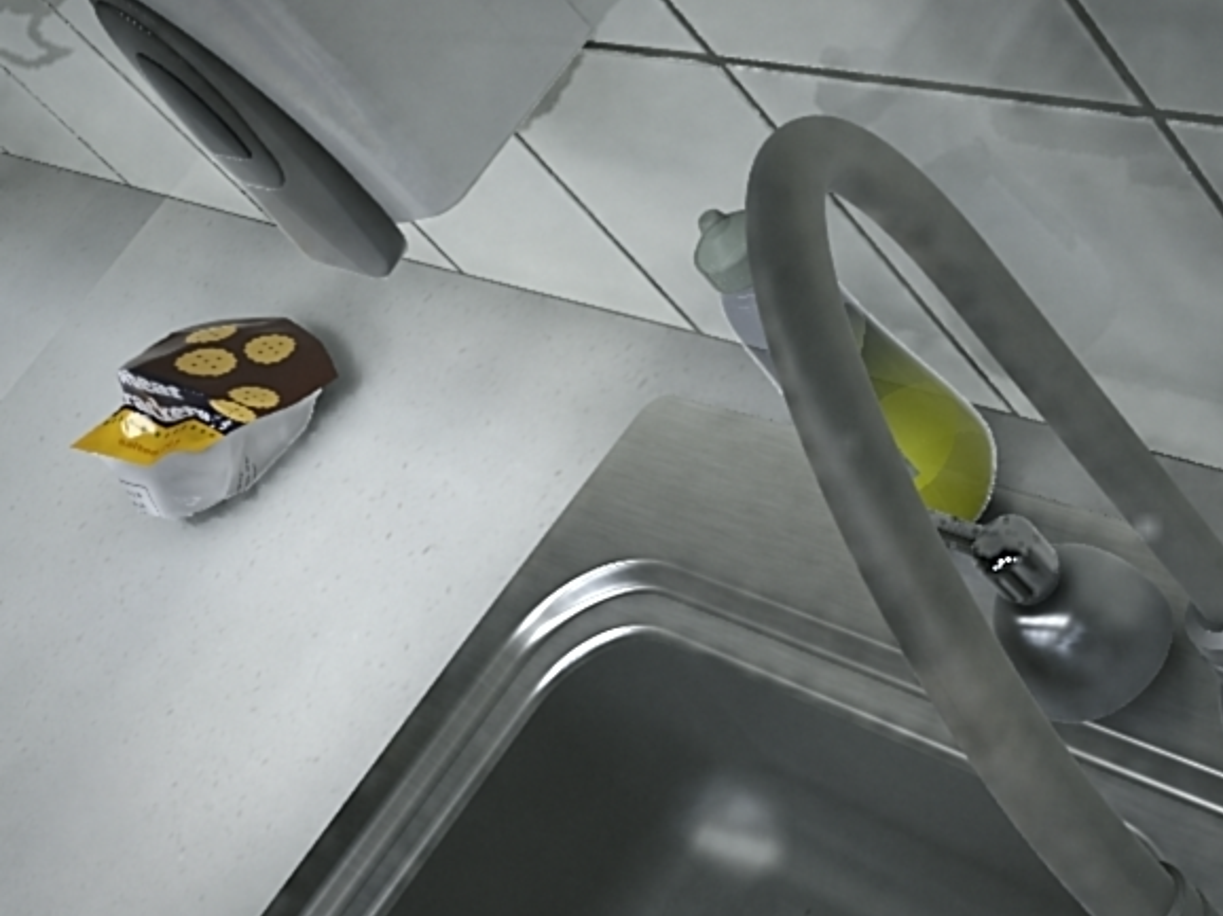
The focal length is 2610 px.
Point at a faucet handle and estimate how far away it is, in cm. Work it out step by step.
Location: (1029, 568)
Edge pixels: (975, 566), (1019, 516)
Size in pixels = √((1019 − 975)² + (566 − 516)²) = 67 px
Physical size ≈ 2.2 cm
Distance from the camera = focal length × physical size / size in pixels = 2610 × 2.2 / 67 = 85.7 cm
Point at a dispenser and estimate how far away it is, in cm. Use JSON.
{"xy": [246, 136], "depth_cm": 89.4}
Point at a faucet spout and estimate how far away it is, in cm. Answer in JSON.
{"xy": [974, 665], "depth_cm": 50.4}
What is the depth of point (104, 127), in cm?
153.6
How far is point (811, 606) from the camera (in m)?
0.989
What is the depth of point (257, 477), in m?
1.306
